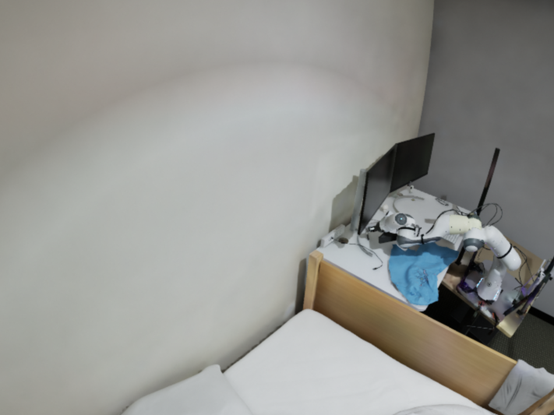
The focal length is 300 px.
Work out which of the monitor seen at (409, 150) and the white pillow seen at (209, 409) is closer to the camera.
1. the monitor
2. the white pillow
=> 2. the white pillow
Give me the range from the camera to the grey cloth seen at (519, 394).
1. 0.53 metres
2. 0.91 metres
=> 2. 0.91 metres
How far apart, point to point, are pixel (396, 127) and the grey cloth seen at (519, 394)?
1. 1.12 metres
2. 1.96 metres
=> 2. 1.96 metres
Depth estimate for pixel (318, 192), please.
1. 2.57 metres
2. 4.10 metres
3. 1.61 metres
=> 3. 1.61 metres
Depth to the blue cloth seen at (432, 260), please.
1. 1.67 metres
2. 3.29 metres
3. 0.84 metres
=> 1. 1.67 metres
